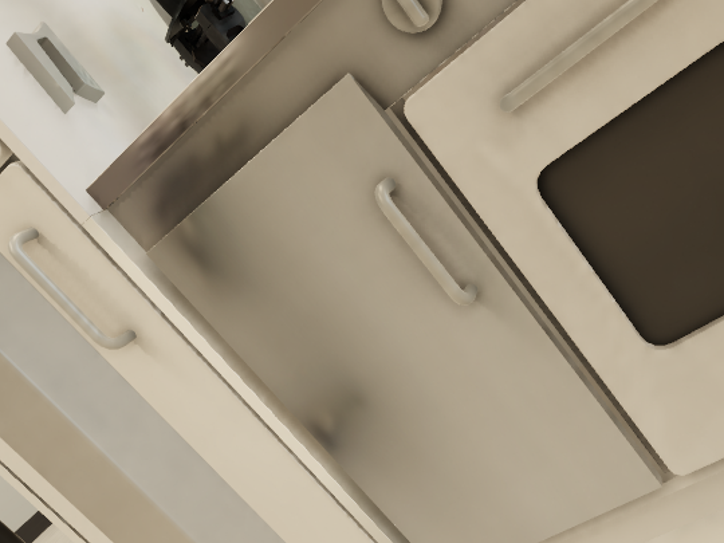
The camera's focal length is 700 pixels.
Q: how far apart the cupboard door @ (374, 323) and the spot at (160, 319)
A: About 173 millimetres
Q: Determine whether the cupboard door @ (374, 323) is positioned at a distance of less than 300 millimetres from the camera. True or false?
A: False
Q: Report the depth value at the spot at (142, 124).
A: About 668 millimetres
Q: what is distance of the spot at (314, 213) to the camera
A: About 504 millimetres
Q: In this picture, how far from the camera is the spot at (170, 121)?
A: About 525 millimetres
Q: I'd like to know which is nearer the camera: the spot at (166, 461) or the spot at (630, 161).
A: The spot at (166, 461)
Q: hey which is further back, the spot at (160, 319) or the spot at (465, 248)
A: The spot at (160, 319)
Q: Between the spot at (465, 248) and the spot at (166, 461), how far is it?
A: About 271 millimetres
